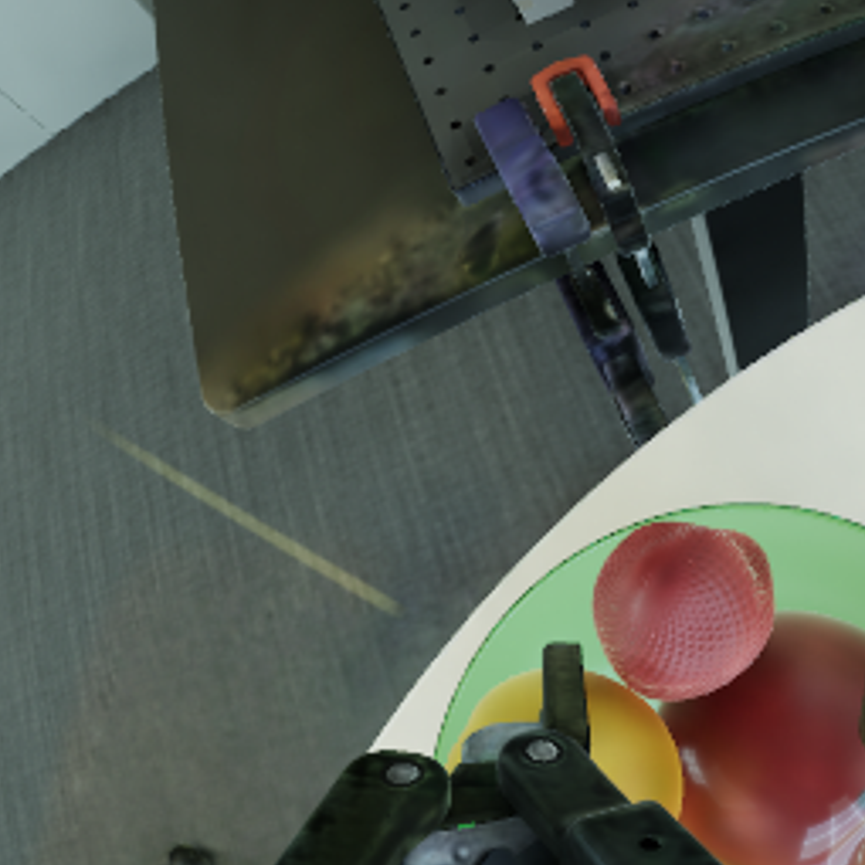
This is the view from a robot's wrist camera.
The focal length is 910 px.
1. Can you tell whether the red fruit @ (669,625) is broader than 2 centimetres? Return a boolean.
True
